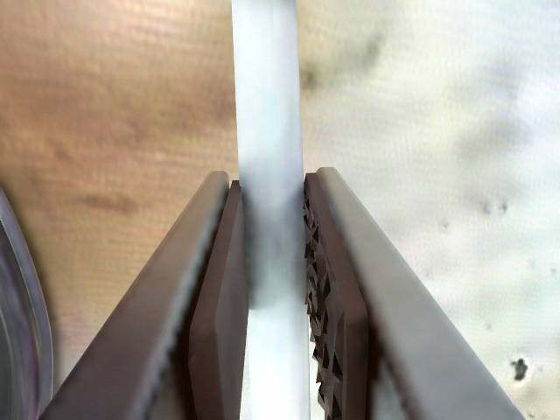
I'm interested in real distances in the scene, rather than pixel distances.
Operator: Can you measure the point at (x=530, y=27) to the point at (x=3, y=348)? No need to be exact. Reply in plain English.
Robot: Approximately 23 centimeters.
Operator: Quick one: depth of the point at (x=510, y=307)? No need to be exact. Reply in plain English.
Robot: That's 19 centimeters.
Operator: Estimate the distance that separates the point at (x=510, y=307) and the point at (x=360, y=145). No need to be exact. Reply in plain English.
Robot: The distance is about 10 centimeters.
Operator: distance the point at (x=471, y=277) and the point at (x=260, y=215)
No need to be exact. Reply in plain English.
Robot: 14 centimeters or so.
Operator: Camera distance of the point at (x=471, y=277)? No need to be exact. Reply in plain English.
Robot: Maybe 18 centimeters.
